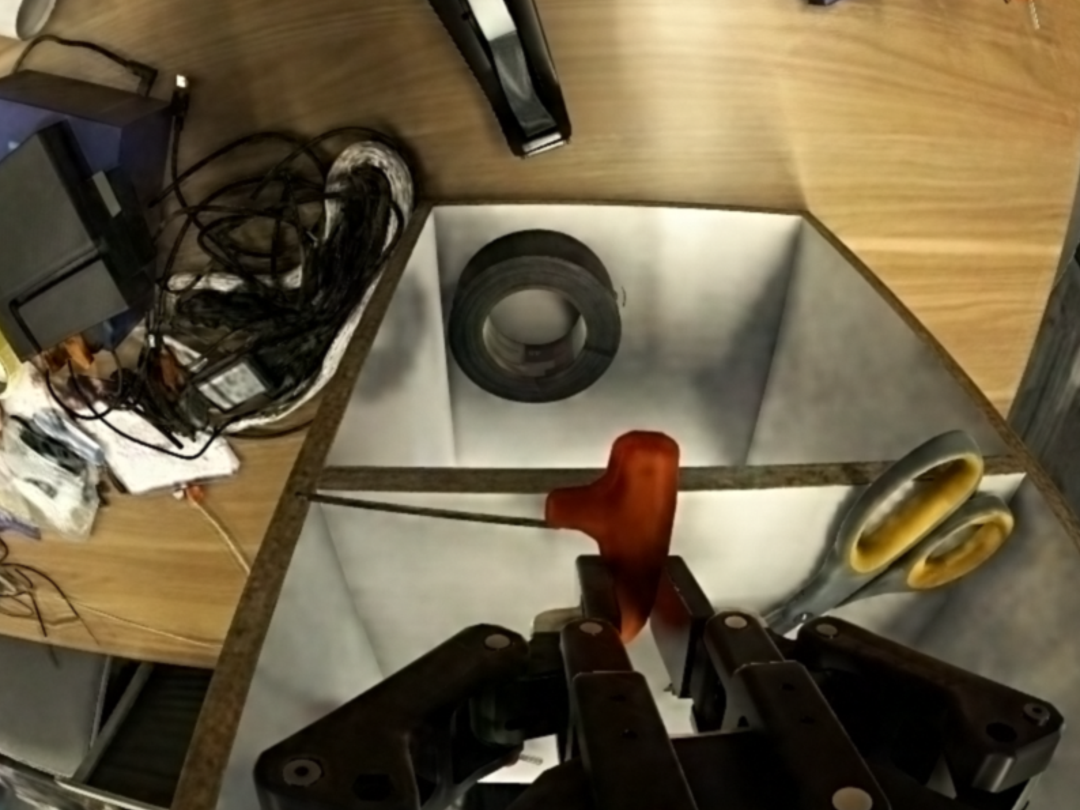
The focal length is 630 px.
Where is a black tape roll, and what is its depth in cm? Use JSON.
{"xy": [476, 287], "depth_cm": 43.6}
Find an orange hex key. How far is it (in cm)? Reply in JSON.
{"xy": [626, 519], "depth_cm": 14.7}
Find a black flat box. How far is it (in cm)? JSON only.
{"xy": [42, 256], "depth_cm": 36.2}
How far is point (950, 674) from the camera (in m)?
0.089
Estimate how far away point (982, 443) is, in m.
0.239
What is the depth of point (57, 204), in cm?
34.0
